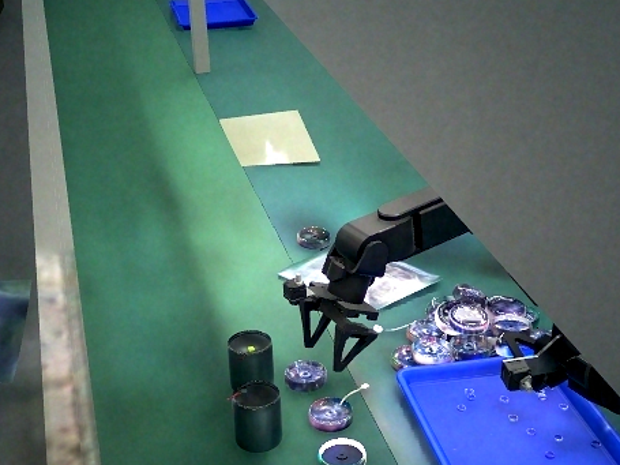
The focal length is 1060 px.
- Give an estimate of the distance between the black cylindrical container located at x=254, y=426 and the long pale side rail located at x=71, y=385. Answer in a sentence.
- From the black cylindrical container located at x=254, y=426 to the long pale side rail located at x=71, y=385 it is 0.3 m.
- what depth is the long pale side rail located at x=71, y=385 at
Answer in a sentence.
- The camera is separated from the long pale side rail located at x=71, y=385 by 1.6 m.
- Camera-to-black cylindrical container located at x=254, y=426 range? Answer in a sentence.
- Looking through the camera, the black cylindrical container located at x=254, y=426 is about 1.4 m away.
- What's the spatial distance between point x=604, y=334 and point x=335, y=127? Answer in a sentence.
- Taking depth into account, point x=604, y=334 and point x=335, y=127 are 1.8 m apart.
- Quick one: depth of point x=389, y=284? Tell me briefly.
- The distance between the lens and point x=389, y=284 is 1.8 m.
- What's the depth of point x=335, y=127 in this frame? Tell me briefly.
- Along the camera's viewing axis, point x=335, y=127 is 2.6 m out.
- How much distance lies between point x=389, y=284 and point x=564, y=113, point to point? Answer in a sentence.
- The actual distance between point x=389, y=284 and point x=564, y=113 is close to 1.1 m.
- Estimate the true distance between point x=398, y=332 and point x=481, y=127. Tell me briefly.
- The Euclidean distance from point x=398, y=332 to point x=481, y=127 measures 0.8 m.
